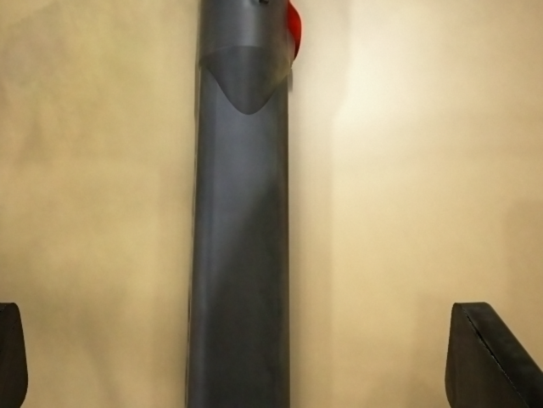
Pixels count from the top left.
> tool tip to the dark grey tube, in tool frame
left 0.5 cm, up 0.6 cm, forward 7.3 cm
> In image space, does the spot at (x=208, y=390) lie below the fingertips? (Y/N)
Y
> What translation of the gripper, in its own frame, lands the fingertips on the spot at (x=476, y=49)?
right 9.1 cm, up 4.7 cm, forward 13.3 cm
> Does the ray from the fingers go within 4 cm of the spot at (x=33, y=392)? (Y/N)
N
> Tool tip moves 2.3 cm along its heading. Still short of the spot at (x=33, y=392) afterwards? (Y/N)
Y
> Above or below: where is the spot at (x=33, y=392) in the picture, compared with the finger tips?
below
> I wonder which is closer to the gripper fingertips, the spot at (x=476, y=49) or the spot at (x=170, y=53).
the spot at (x=170, y=53)
